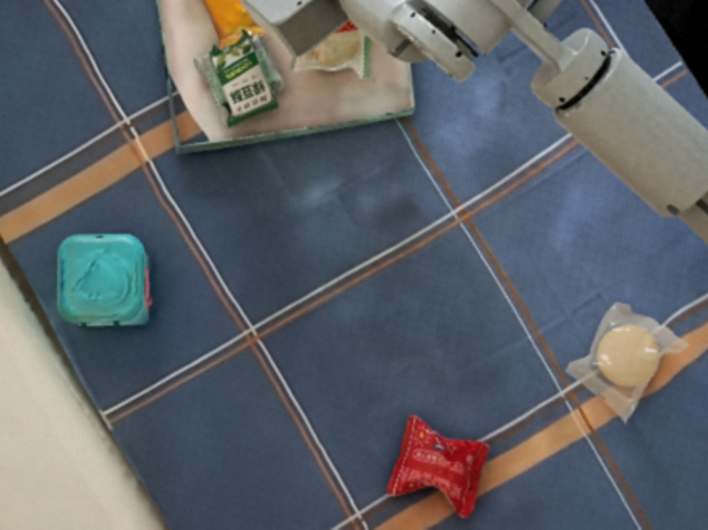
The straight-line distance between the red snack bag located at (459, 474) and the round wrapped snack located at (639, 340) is 0.21 m.
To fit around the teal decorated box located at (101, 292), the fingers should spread 0.09 m.
